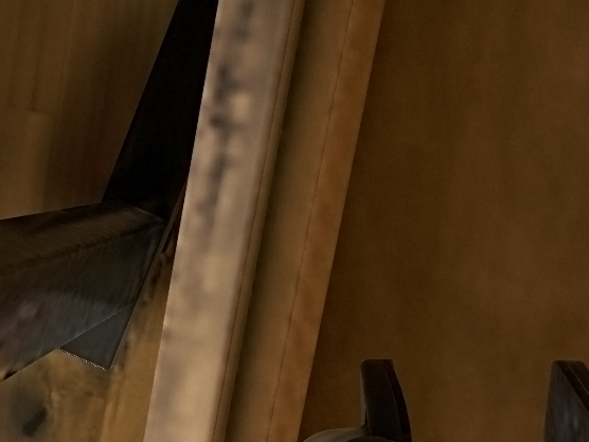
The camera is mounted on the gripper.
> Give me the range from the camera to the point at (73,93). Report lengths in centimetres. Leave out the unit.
93.7
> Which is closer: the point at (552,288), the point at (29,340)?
point at (552,288)
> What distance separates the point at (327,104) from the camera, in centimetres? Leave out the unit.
20.5
